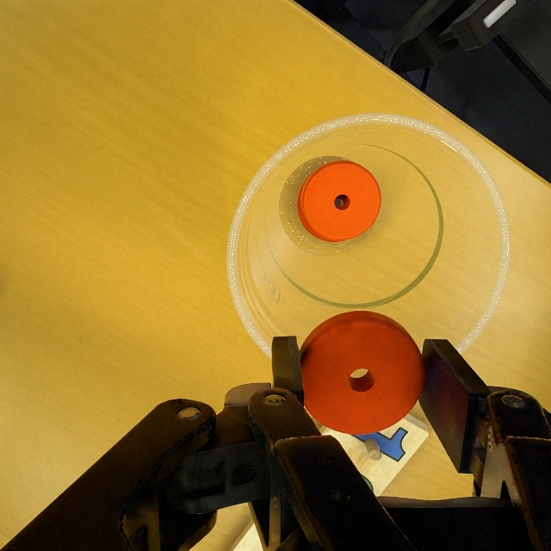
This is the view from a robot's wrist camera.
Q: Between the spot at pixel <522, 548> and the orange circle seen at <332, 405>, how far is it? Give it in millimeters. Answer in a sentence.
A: The spot at pixel <522, 548> lies at a distance from the orange circle seen at <332, 405> of about 83 millimetres.
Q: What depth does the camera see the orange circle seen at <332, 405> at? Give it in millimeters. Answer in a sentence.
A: The orange circle seen at <332, 405> has a depth from the camera of 163 millimetres.
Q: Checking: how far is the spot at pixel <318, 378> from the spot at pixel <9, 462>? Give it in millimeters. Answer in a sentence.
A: Measured in 3D, the distance from the spot at pixel <318, 378> to the spot at pixel <9, 462> is 249 millimetres.
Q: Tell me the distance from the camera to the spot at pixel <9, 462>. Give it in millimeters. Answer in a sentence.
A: The spot at pixel <9, 462> is at a depth of 324 millimetres.
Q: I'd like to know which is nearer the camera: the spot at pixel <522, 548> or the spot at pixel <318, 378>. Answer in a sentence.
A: Between the spot at pixel <522, 548> and the spot at pixel <318, 378>, the lens is nearest to the spot at pixel <522, 548>.
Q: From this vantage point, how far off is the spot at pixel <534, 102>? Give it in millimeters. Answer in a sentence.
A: Measured from the camera, the spot at pixel <534, 102> is 1241 millimetres away.
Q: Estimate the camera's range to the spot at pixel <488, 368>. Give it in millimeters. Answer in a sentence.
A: From the viewpoint of this photo, the spot at pixel <488, 368> is 316 millimetres away.
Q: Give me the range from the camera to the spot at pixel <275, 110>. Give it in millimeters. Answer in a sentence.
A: The camera is separated from the spot at pixel <275, 110> by 270 millimetres.
